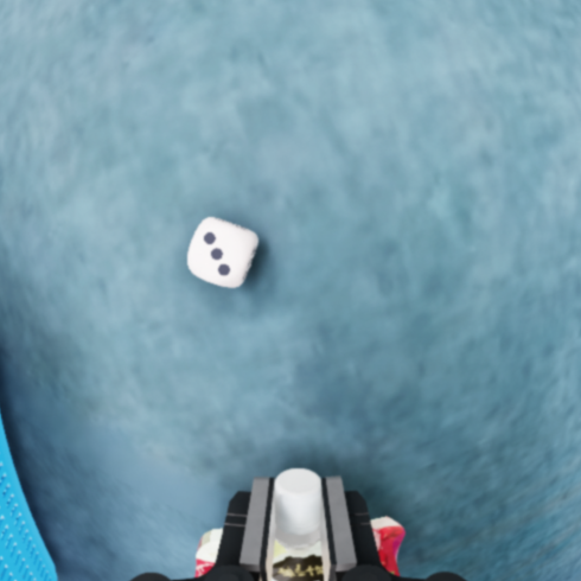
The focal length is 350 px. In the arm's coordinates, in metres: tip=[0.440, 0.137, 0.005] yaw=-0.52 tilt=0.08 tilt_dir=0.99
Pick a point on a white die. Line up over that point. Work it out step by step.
White die: pixel (225, 265)
Spot straight below the gripper: (297, 495)
Offset right in the picture ≈ -0.020 m
Offset up in the picture ≈ 0.079 m
Picture right, in the arm's axes = (cos(yaw), sin(yaw)) = (cos(-0.52), sin(-0.52)) = (0.868, -0.497)
Picture up, in the arm's axes = (-sin(yaw), cos(yaw)) = (0.497, 0.868)
Move = offset right × picture right + offset up × picture up = -0.020 × (0.868, -0.497) + 0.079 × (0.497, 0.868) = (0.022, 0.079) m
Target = tip + move = (0.440, 0.137) + (0.022, 0.079) = (0.462, 0.216) m
Length of the move = √(0.022² + 0.079²) = 0.082 m
Lined up to begin with (within 0.02 m)? 0.082 ≥ 0.02, so no
